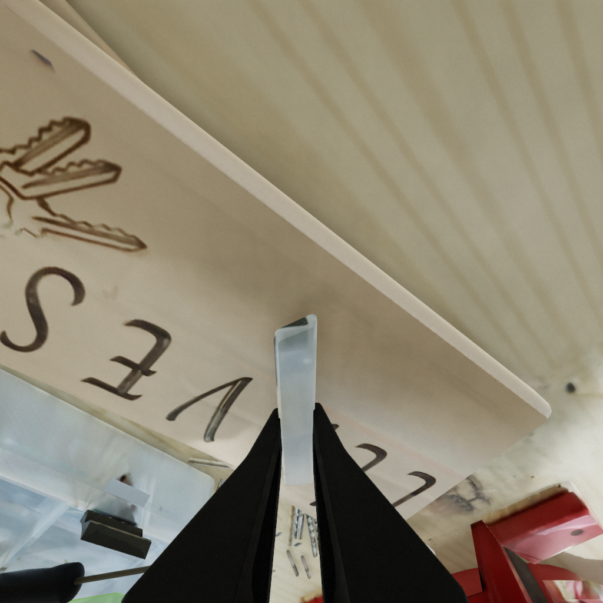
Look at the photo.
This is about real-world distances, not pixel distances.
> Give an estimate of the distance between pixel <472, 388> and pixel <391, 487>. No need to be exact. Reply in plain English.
The distance is about 8 cm.
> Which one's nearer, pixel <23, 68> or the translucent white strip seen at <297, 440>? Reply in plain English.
Pixel <23, 68>, it seems.
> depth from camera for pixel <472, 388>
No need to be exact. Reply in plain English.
About 14 cm.
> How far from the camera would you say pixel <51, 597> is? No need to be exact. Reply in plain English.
About 16 cm from the camera.
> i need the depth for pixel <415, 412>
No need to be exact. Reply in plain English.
Pixel <415, 412> sits about 14 cm away.
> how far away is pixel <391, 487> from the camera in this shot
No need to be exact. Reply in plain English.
It's roughly 16 cm from the lens.
